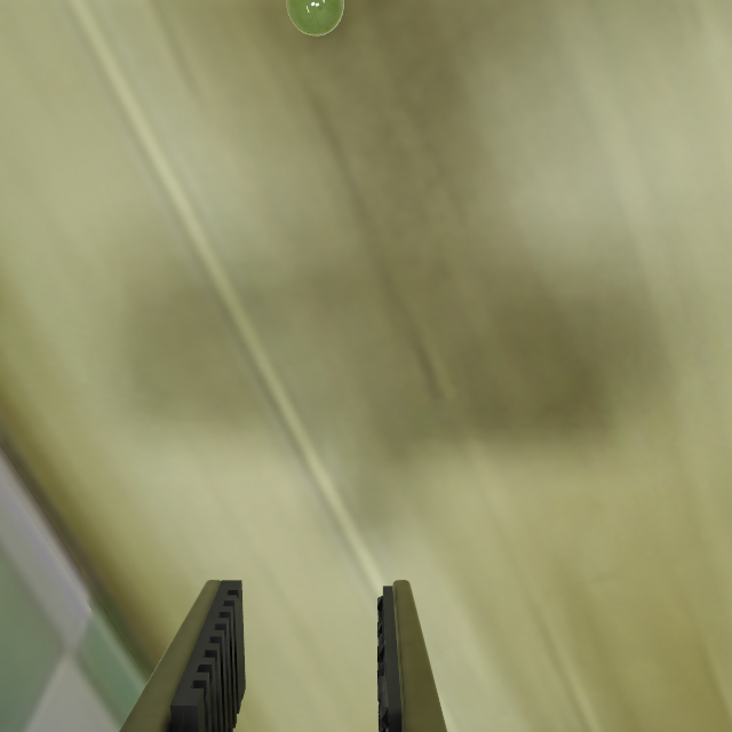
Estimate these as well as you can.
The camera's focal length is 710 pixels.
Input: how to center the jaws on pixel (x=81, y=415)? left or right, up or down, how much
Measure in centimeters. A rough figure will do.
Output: 8 cm left, 2 cm up.
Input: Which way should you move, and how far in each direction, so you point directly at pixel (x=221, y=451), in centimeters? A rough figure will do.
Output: 4 cm left, 1 cm up.
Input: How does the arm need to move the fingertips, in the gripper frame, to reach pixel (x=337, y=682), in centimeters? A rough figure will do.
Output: 0 cm right, 8 cm down, 10 cm forward.
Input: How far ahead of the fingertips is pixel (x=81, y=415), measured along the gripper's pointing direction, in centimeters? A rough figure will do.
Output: Roughly 10 cm.
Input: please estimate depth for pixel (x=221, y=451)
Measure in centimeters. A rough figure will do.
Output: Roughly 23 cm.
